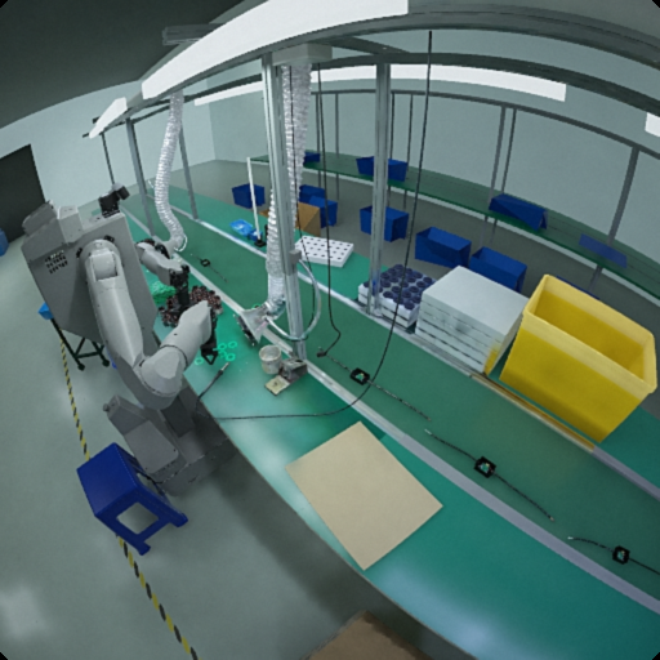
> Need the farther of the foam trays at 480,322 and the beige sheet at 365,512 from the camera.
the foam trays
> From this vantage point, how far off is the metal post at 295,322?
1.137 meters
> Checking: how far is the yellow crate at 579,344 from my camera right now?
0.813 meters
> What's the depth of the green conveyor belt at 500,436 in this frame?
0.980 meters
